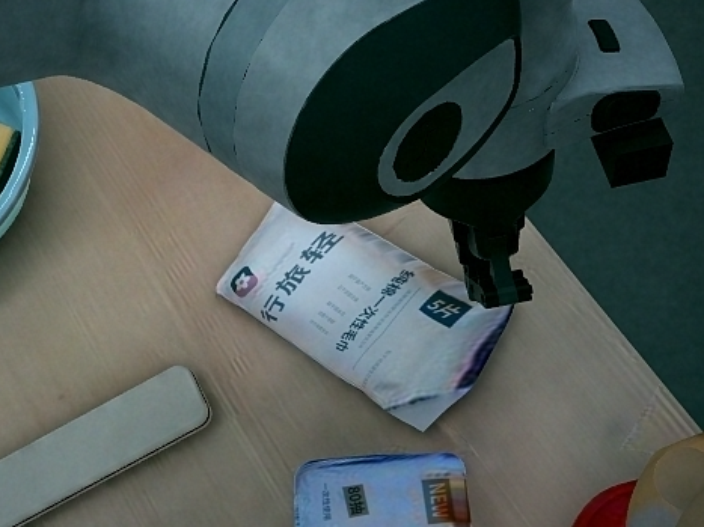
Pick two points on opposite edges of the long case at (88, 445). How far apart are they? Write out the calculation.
Physical span ≈ 4.6 cm
Opposite edges: (75, 420), (106, 478)
Span in the image = √((106 - 75)² + (478 - 420)²) = 66 px
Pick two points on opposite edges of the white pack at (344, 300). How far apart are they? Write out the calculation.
Physical span ≈ 18.4 cm
Opposite edges: (244, 246), (479, 374)
Span in the image = √((479 - 244)² + (374 - 246)²) = 268 px
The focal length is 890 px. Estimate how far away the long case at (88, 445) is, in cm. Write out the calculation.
Depth = focal length × physical span / span in the image = 890 × 4.6 / 66 = 62.0 cm
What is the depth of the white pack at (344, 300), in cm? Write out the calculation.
Depth = focal length × physical span / span in the image = 890 × 18.4 / 268 = 61.1 cm
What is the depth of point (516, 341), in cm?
58.9
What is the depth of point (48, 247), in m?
0.689
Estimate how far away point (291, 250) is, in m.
0.626
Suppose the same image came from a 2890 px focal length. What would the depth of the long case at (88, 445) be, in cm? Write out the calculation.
Depth = focal length × physical span / span in the image = 2890 × 4.6 / 66 = 201.4 cm
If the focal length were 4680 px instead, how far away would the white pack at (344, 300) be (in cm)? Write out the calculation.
Depth = focal length × physical span / span in the image = 4680 × 18.4 / 268 = 321.3 cm
